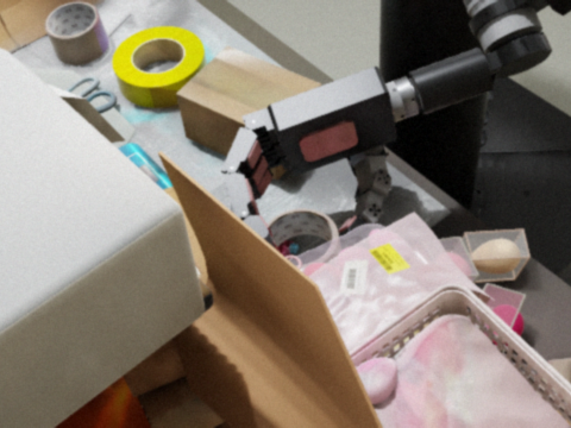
(1) Would the clear case at (493,265) be farther from the viewpoint than the yellow tape roll at (132,58)? (yes/no)
Solution: no
(2) Need depth of the spot at pixel (224,403) from the camera.
Solution: about 28.6 inches
(3) Estimate depth: the spot at pixel (500,226).
Solution: about 57.9 inches
